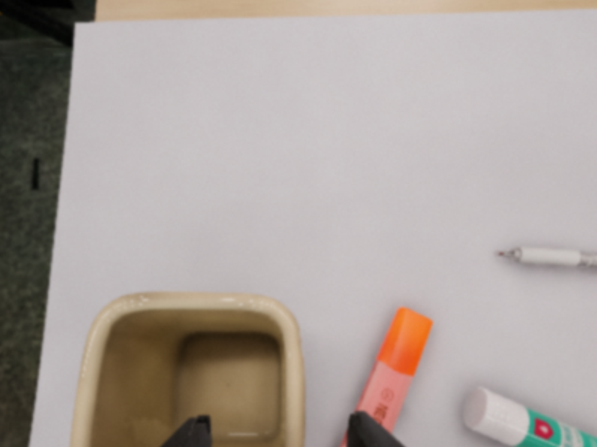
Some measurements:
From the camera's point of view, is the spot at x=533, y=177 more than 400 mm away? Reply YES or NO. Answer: NO
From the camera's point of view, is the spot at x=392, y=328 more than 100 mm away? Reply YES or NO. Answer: YES
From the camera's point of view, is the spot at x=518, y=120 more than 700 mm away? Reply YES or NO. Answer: NO
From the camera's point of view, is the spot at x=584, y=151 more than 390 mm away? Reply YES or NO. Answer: NO
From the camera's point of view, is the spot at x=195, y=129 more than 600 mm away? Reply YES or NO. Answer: NO
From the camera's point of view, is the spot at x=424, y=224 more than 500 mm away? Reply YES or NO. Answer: NO
